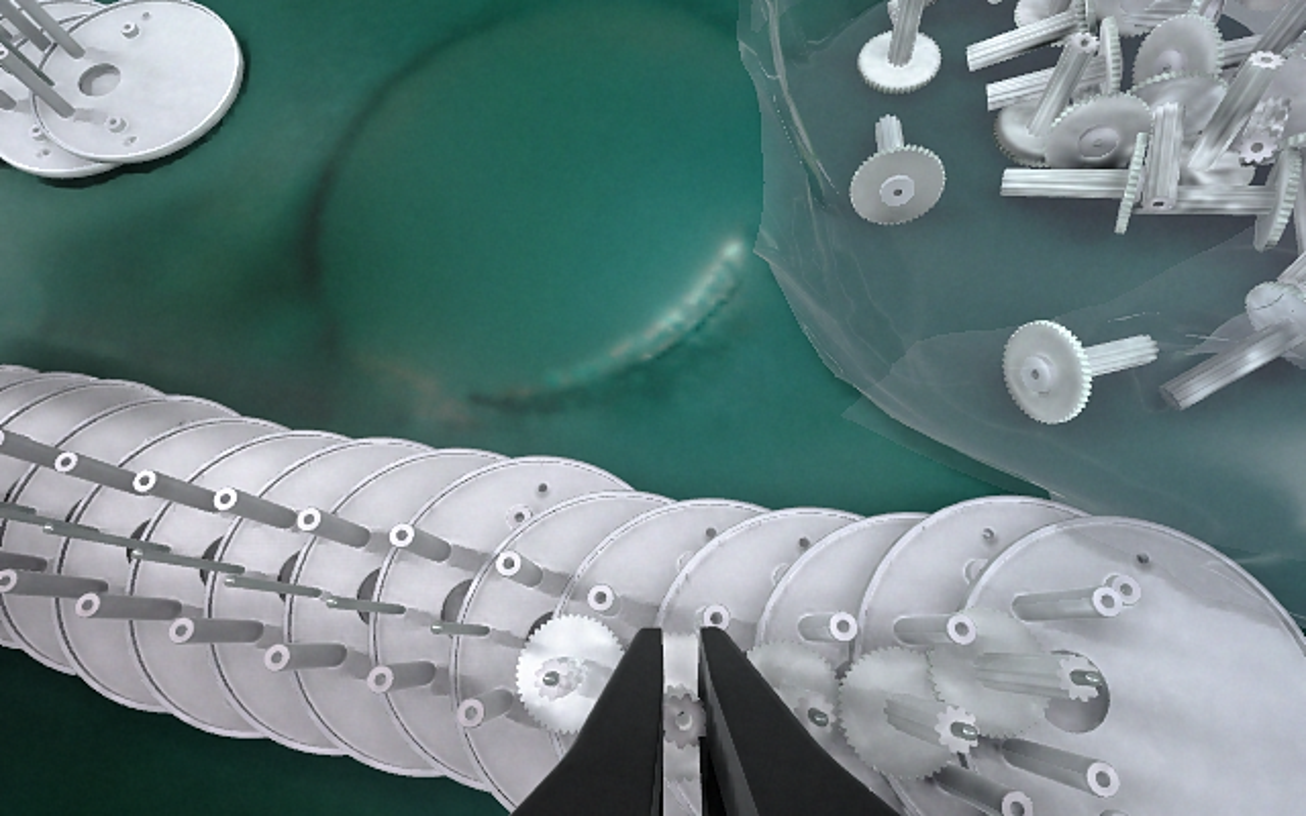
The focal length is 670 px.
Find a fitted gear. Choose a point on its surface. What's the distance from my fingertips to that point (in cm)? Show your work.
Where the fingertips would meet: pixel (679, 664), depth ≈ 9.1 cm
Fitted gear: pixel (892, 698), depth ≈ 11.4 cm
Forward = object depth - fingertip depth = 11.4 - 9.1 = 2.3 cm
Right of the fingertips ≈ 3.7 cm
Down from the fingertips ≈ 1.5 cm
Distance = √(forward² + right² + down²) = √(2.3² + 3.7² + 1.5²) = 4.6 cm
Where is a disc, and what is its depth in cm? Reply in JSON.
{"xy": [809, 610], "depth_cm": 12.6}
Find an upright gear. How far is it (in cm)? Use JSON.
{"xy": [913, 68], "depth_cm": 17.5}
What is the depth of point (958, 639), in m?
0.099
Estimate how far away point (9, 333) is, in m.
0.197
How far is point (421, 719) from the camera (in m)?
0.131
